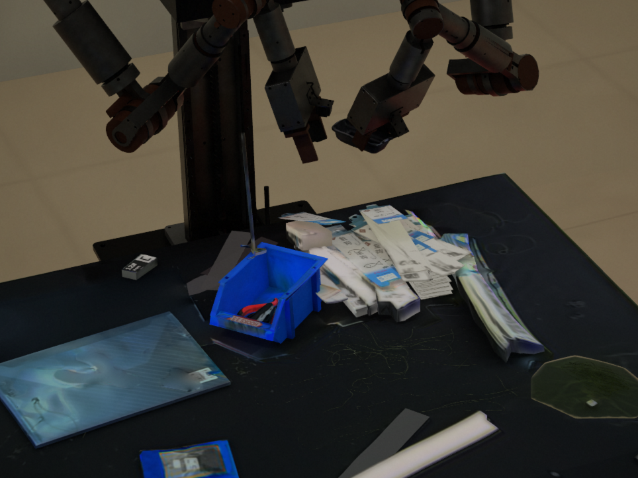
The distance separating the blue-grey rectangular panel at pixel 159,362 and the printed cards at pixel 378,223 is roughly 0.45 meters.
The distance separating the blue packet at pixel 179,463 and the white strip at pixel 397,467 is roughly 0.32 meters.
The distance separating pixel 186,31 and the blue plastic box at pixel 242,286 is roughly 0.73 meters.
